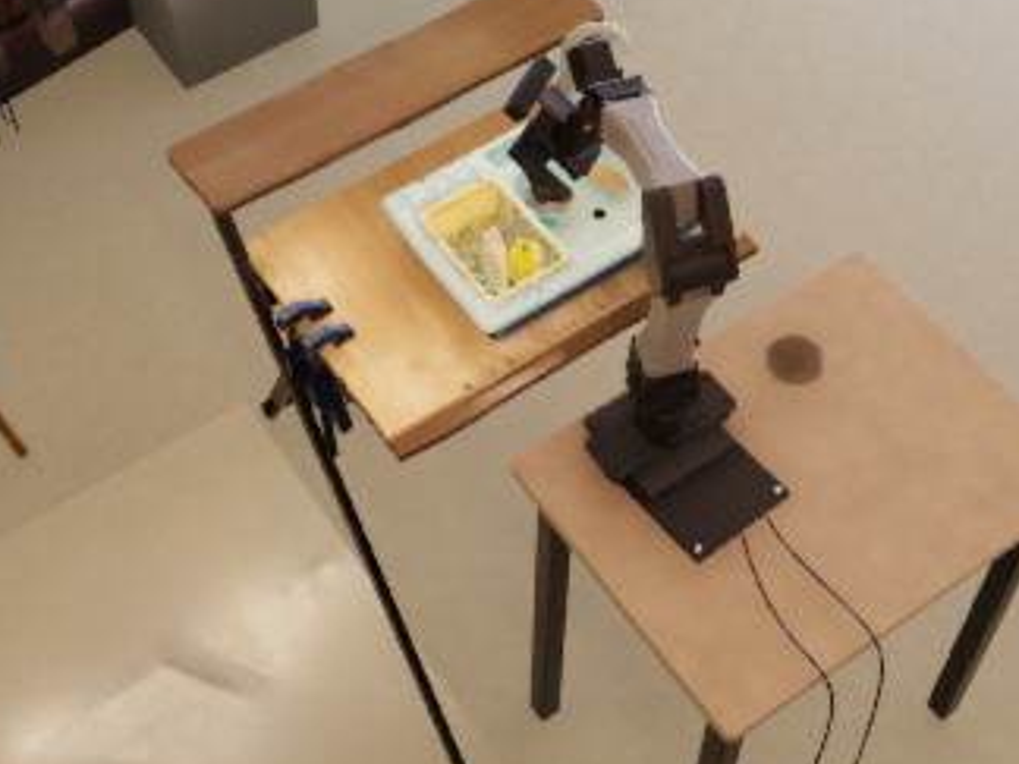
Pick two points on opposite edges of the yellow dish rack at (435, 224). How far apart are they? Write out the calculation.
Real size ≈ 12.2 cm
Edges: (456, 267), (525, 210)
Size in pixels = √((525 − 456)² + (267 − 210)²) = 89 px
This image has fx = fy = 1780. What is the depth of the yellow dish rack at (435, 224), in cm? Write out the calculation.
Distance = focal length × real size ÷ size in pixels = 1780 × 12.2 ÷ 89 = 244.0 cm
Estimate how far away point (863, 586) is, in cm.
215.4
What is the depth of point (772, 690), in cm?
207.4
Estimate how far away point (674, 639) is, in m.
2.12
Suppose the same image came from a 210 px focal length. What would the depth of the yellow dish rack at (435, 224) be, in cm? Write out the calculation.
Distance = focal length × real size ÷ size in pixels = 210 × 12.2 ÷ 89 = 28.8 cm
